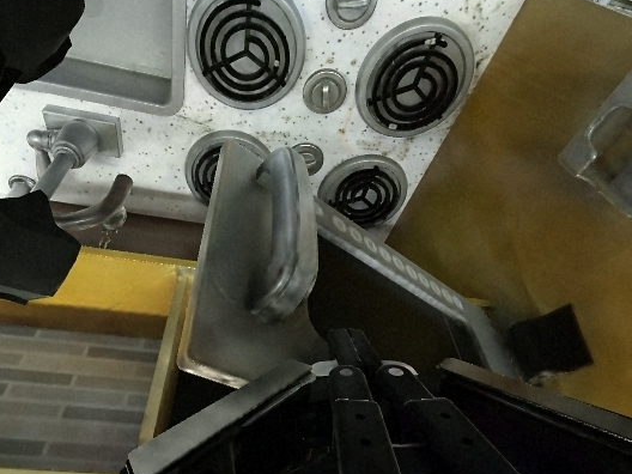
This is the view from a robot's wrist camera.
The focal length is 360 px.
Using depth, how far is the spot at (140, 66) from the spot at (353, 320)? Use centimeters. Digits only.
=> 46.8
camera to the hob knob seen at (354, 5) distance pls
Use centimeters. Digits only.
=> 39.8
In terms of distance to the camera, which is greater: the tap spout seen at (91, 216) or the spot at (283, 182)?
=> tap spout seen at (91, 216)
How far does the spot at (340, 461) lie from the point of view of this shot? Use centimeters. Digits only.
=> 7.4
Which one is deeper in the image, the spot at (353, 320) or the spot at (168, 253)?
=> spot at (168, 253)
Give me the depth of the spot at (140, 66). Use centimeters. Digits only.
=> 48.5
